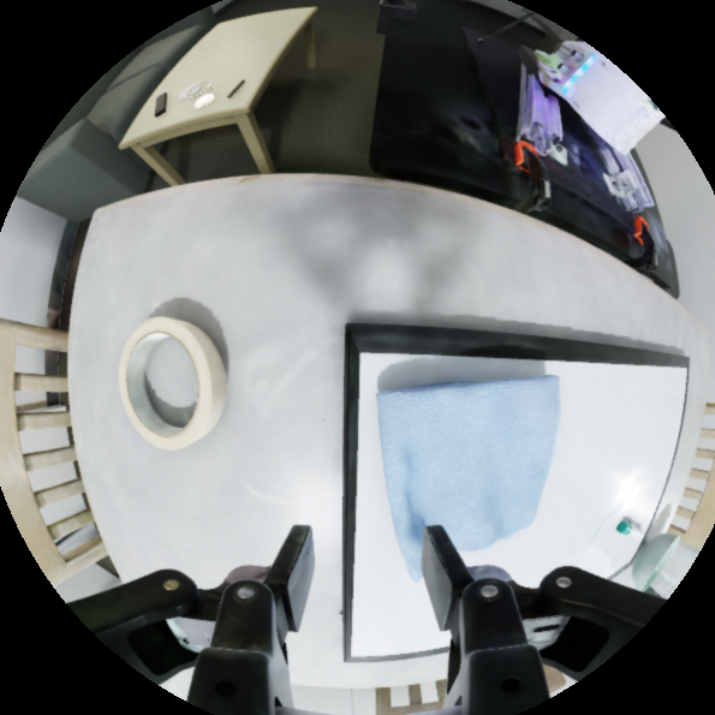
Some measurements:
sensor-to-blue towel at (477, 462) distance: 163 mm
distance camera to the spot at (383, 492): 180 mm
estimated 3D distance, the blue towel at (477, 462) to the spot at (504, 242): 181 mm
the spot at (541, 401) range from camera: 150 mm
depth at the spot at (308, 228): 186 mm
the spot at (289, 297) depth from viewpoint: 187 mm
